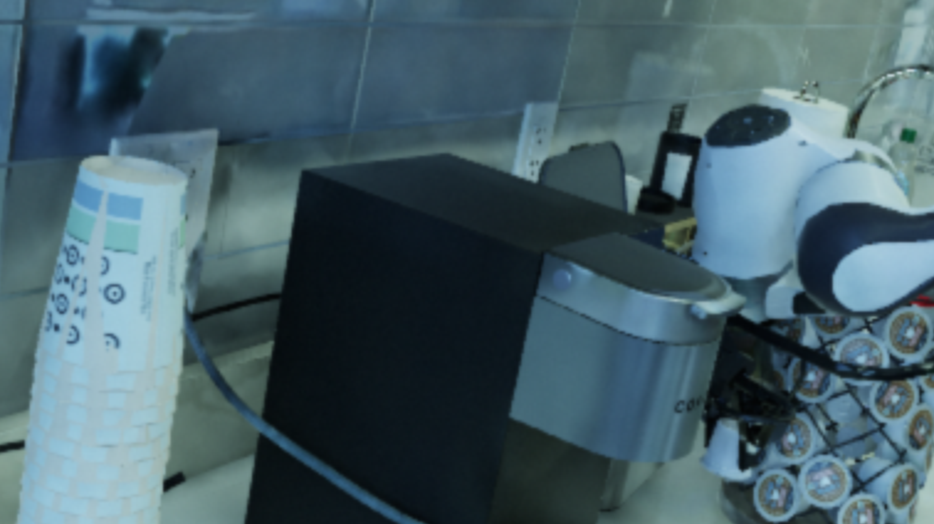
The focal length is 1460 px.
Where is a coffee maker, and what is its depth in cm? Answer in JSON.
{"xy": [460, 406], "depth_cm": 108.7}
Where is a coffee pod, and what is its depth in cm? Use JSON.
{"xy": [863, 515], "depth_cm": 140.7}
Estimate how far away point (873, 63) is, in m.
2.84
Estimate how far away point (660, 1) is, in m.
1.92
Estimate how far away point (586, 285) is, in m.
1.02
